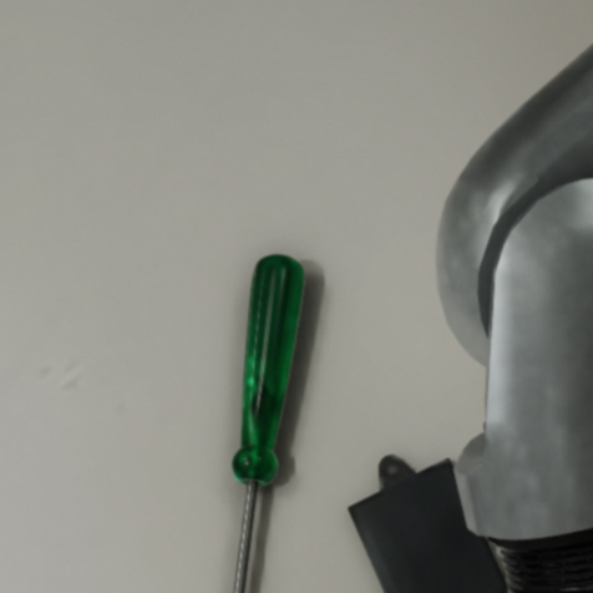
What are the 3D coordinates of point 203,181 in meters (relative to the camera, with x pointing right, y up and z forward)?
(-0.039, 0.048, 1.140)

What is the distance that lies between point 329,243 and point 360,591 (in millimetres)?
149

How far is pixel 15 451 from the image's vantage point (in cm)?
111.9

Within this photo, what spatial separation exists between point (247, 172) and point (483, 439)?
39.4 centimetres

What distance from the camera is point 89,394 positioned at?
1119 mm

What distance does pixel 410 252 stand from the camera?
1.101 meters

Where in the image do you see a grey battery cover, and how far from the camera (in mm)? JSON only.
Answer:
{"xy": [449, 564], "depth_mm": 1044}

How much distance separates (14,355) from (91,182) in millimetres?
82

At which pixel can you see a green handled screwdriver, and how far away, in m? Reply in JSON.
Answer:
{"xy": [280, 292], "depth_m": 1.089}

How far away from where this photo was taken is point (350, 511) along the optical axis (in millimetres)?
1064

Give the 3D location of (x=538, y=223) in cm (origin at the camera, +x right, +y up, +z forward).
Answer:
(6.4, 1.9, 71.5)

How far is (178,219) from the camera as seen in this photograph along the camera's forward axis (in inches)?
44.76

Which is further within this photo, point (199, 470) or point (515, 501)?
point (199, 470)

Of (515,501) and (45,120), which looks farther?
(45,120)

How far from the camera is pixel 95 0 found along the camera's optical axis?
3.900ft

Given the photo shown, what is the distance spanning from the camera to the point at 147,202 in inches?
45.05

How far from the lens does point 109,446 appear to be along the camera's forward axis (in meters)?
1.107

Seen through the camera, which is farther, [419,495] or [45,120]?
[45,120]
